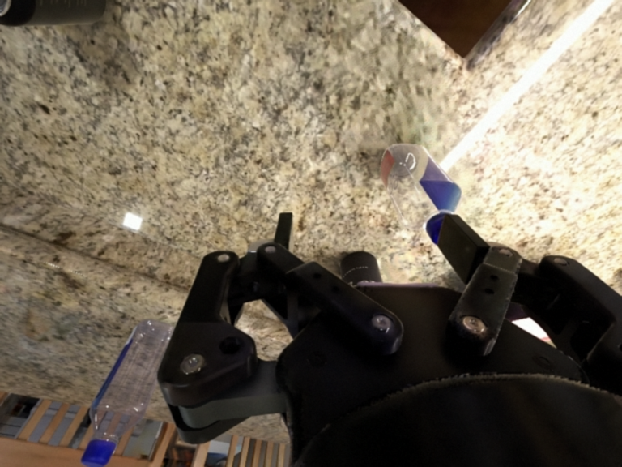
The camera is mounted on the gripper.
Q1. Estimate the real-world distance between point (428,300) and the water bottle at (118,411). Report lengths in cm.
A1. Around 43.3 cm

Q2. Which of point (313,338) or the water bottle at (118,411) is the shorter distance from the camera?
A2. Point (313,338)

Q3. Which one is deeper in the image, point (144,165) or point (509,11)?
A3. Point (144,165)

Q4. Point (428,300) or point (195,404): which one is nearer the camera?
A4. Point (195,404)

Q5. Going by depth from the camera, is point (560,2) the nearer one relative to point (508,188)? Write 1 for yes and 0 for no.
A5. 1

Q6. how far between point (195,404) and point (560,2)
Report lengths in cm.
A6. Around 47.9 cm

